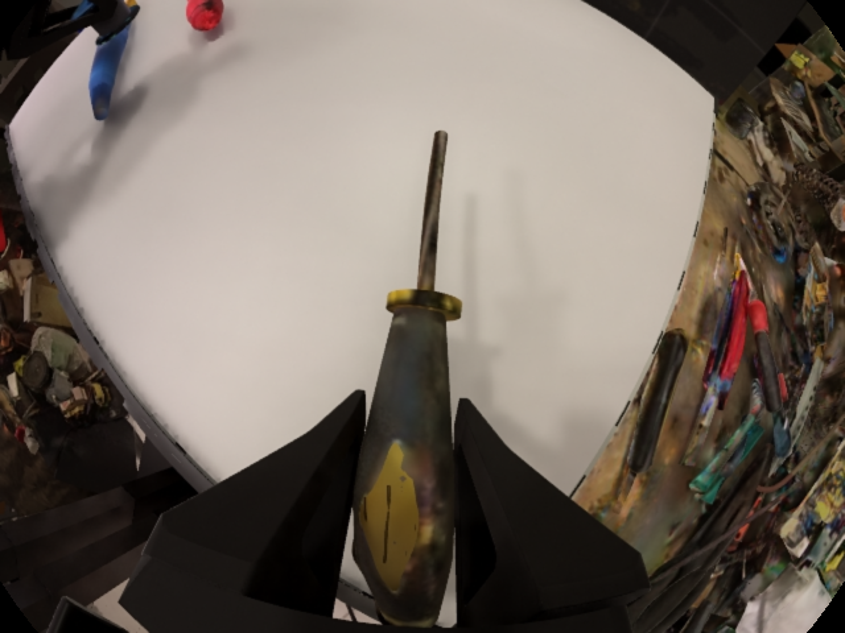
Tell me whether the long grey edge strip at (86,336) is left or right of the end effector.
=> Left.
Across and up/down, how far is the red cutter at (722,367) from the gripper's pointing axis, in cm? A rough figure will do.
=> Right by 24 cm, then down by 5 cm.
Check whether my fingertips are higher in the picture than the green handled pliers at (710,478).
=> Yes.
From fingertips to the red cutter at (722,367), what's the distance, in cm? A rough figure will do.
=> 26 cm.
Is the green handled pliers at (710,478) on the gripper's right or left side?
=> Right.
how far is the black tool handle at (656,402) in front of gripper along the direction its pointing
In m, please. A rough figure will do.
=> 0.06 m.
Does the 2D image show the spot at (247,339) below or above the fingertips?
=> Above.
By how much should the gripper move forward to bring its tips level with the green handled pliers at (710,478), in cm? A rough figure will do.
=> 2 cm.
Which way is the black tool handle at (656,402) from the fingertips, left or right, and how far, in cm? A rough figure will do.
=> Right by 16 cm.
